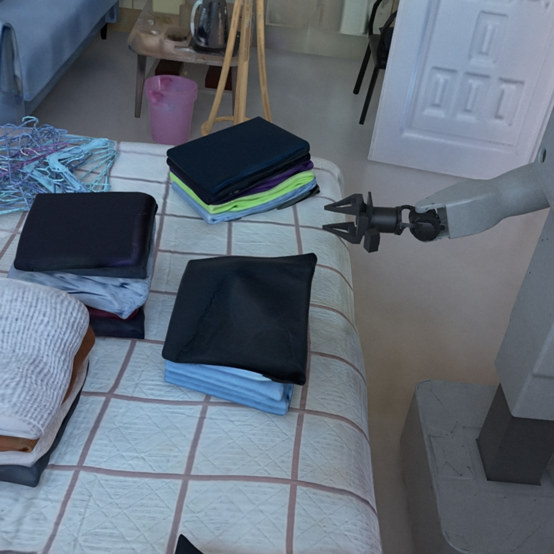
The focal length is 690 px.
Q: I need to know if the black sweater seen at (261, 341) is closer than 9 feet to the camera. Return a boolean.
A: True
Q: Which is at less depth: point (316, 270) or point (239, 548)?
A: point (239, 548)
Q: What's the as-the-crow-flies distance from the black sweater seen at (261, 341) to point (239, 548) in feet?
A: 1.2
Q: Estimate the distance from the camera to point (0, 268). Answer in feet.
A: 5.0
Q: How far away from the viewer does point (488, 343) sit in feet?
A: 7.6
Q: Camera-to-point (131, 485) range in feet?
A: 3.6
